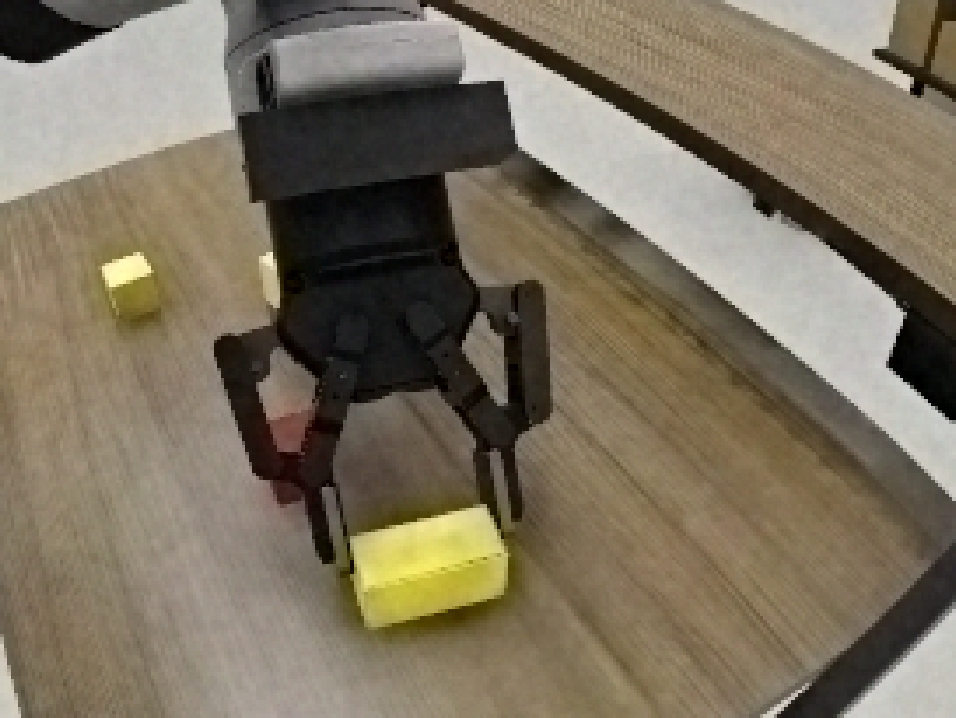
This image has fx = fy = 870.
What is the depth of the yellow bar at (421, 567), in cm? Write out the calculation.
True span ≈ 6.4 cm
Opposite edges: (354, 584), (506, 546)
Apparent span = √((506 − 354)² + (584 − 546)²) = 157 px
Depth = focal length × true span / apparent span = 870 × 6.4 / 157 = 35.5 cm
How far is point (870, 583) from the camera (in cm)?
37.3
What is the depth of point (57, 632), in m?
0.37
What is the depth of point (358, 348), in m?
0.33
